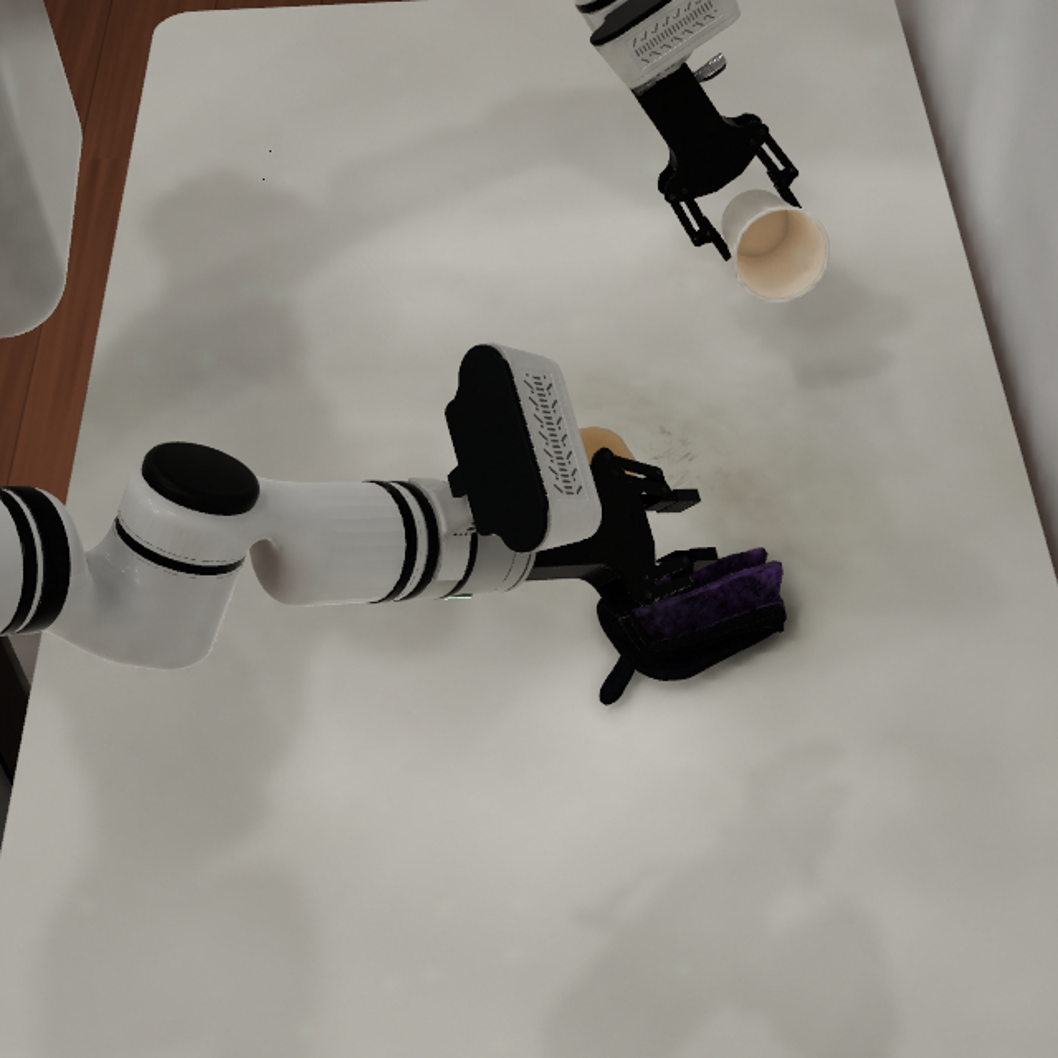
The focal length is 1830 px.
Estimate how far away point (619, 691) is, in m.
1.198
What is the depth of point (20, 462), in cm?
236.5
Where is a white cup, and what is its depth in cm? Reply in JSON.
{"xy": [771, 266], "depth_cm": 137.2}
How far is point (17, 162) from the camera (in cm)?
100.4
